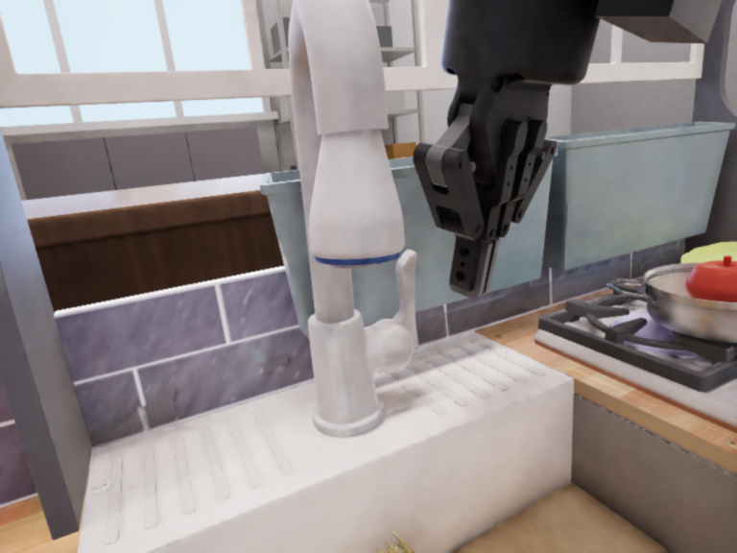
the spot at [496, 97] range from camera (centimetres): 22.2
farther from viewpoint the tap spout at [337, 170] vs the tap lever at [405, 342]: tap lever
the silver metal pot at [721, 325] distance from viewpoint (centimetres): 30.1
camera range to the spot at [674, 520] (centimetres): 29.0
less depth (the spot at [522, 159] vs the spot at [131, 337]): spot at [522, 159]
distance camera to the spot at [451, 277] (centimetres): 28.7
